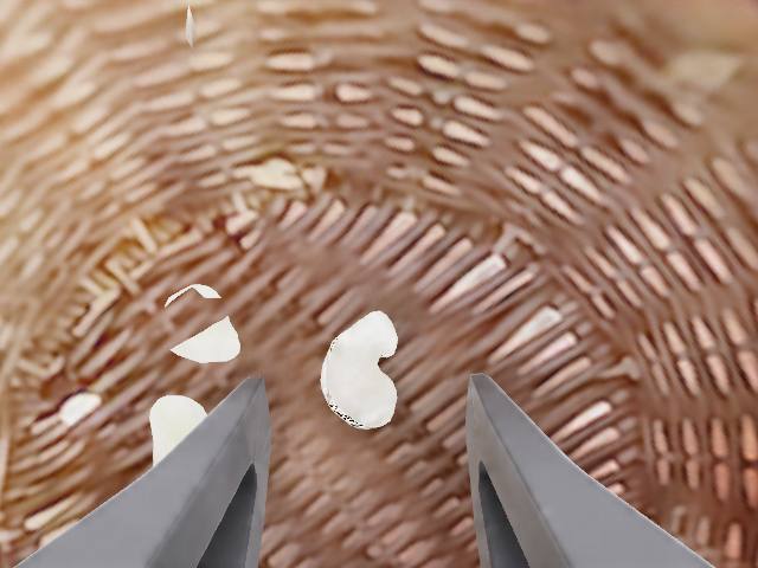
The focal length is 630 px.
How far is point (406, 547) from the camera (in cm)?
13.8
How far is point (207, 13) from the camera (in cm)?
10.3
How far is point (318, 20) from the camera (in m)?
0.105
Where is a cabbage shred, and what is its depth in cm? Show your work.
Position in the image: (340, 375)
Endpoints: (358, 428), (360, 319)
Span in pixels = sqrt((360 - 358)^2 + (428 - 319)^2) = 109 px
Real span: about 2.4 cm
Distance from the camera = focal length * real span / span in pixels = 630 * 2.4 / 109 = 13.9 cm
